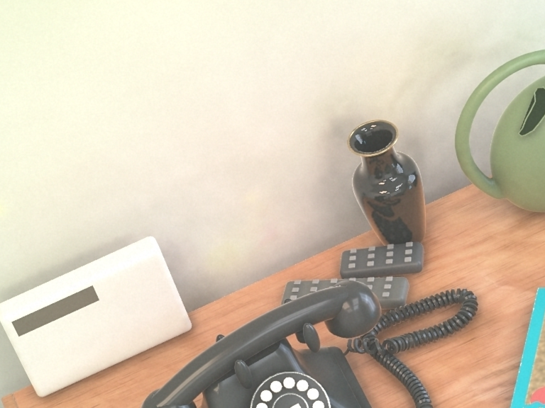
1. What is the true 3D distance from the black vase at (397, 202) to the spot at (79, 18) (m)?
0.38
2. How far are the black telephone at (340, 307) and the dark gray remote control at (362, 263) from each other (m)?
0.20
3. how far apart the spot at (486, 122) and the spot at (524, 306)
(in m)
0.26
4. What's the depth of the dark gray remote control at (362, 263) in this frame (m)?
2.35
5. So how far away from us is the black vase at (397, 202) in this picture (m)?
2.31
6. If I'm looking through this camera, how far away is the black telephone at (340, 307) (m)?
2.16
7. distance camera the spot at (411, 97)
(in m)
2.39
